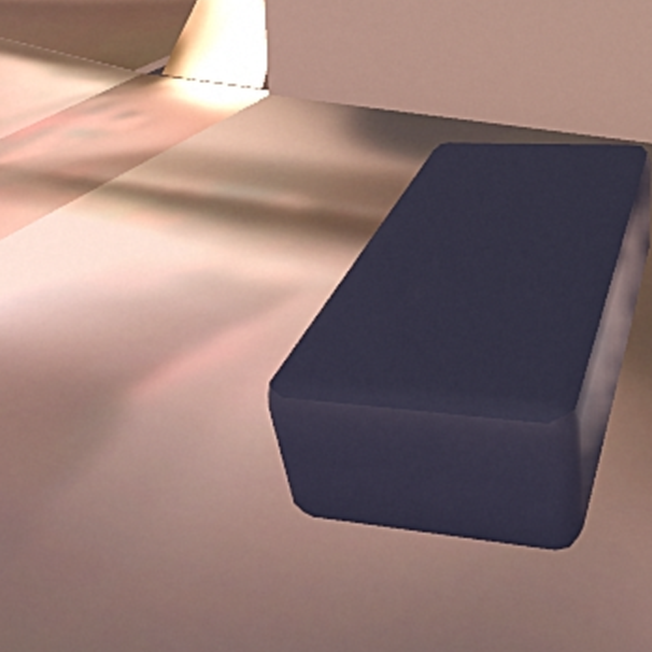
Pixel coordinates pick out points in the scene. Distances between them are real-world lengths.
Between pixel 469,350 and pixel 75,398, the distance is 91mm.
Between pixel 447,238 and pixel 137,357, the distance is 74mm.
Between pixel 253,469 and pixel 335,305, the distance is 34mm.
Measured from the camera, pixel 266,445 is 170mm away.
